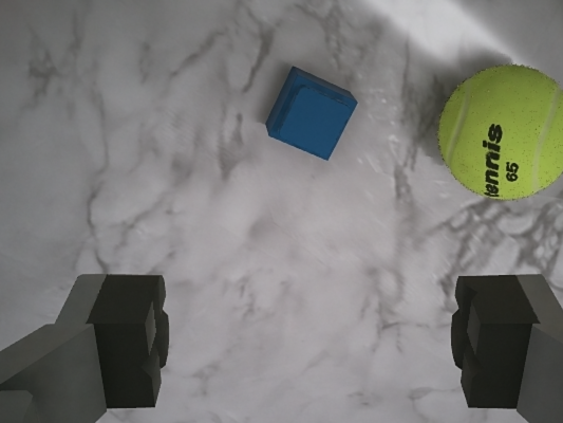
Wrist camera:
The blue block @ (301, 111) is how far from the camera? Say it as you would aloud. three hundred thirty-two millimetres
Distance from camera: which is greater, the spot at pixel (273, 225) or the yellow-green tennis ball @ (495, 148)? the spot at pixel (273, 225)
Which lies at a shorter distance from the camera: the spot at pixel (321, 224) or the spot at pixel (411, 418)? the spot at pixel (321, 224)
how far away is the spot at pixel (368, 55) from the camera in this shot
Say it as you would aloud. three hundred forty-nine millimetres
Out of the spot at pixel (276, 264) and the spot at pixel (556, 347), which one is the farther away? the spot at pixel (276, 264)
